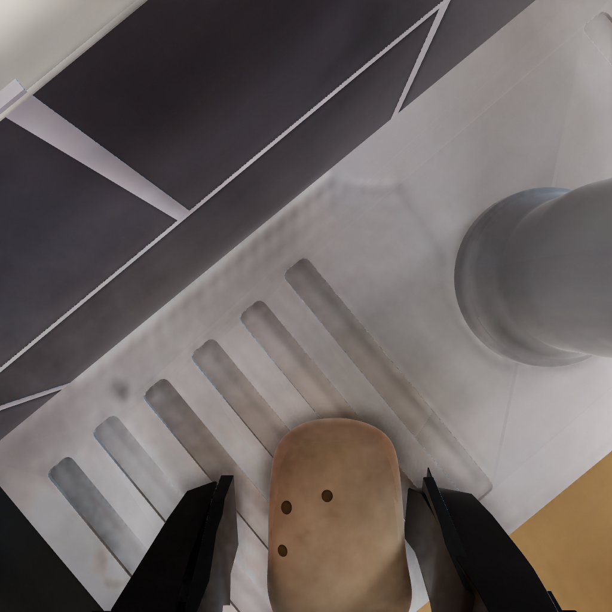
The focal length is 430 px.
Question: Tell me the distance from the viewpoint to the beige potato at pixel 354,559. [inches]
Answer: 3.8 inches

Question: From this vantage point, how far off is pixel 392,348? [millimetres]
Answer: 132 millimetres

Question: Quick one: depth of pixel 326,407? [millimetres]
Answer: 133 millimetres

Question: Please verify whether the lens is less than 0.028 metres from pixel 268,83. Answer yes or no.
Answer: no

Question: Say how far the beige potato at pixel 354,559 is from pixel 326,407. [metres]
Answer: 0.044 metres

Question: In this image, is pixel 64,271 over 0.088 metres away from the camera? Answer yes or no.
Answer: no

